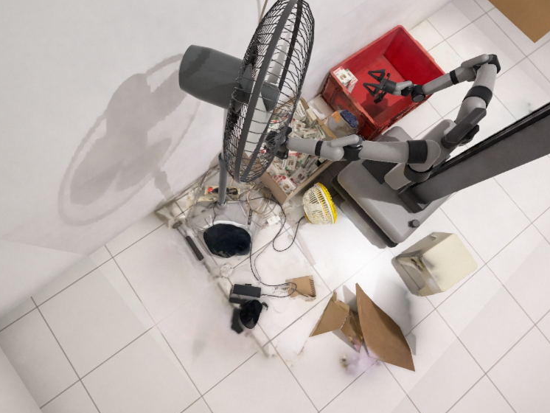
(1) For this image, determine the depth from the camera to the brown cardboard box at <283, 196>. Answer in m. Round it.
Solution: Roughly 1.6 meters.
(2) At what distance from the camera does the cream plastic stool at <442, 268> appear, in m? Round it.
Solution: Close to 1.6 meters.
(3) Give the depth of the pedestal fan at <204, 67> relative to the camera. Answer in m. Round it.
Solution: Close to 0.7 meters.
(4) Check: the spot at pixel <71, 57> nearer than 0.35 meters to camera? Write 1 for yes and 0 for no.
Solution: 0
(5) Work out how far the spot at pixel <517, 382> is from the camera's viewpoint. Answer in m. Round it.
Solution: I'd estimate 1.7 meters.
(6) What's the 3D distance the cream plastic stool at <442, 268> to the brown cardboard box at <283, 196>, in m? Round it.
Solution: That's roughly 0.9 meters.
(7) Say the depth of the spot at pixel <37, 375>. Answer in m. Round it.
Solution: The camera is 1.5 meters from the spot at pixel <37, 375>.
